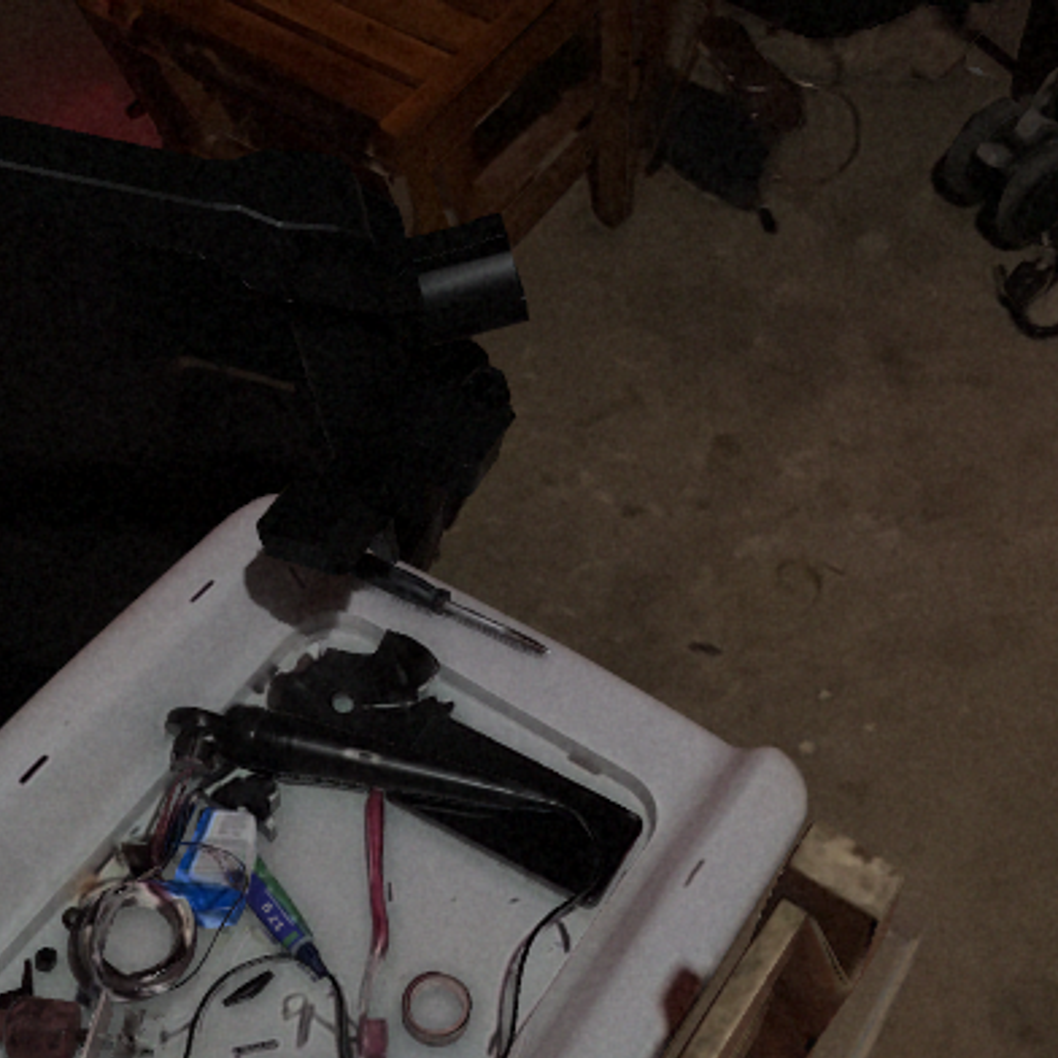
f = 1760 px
(1) The tape roll less wide than 3 inches? Answer yes or no.
Solution: Yes.
(2) What depth would a depth sensor at the camera report for the tape roll? [inches] Roughly is fine. Say it as you would aloud.
Solution: Thirty-nine inches.
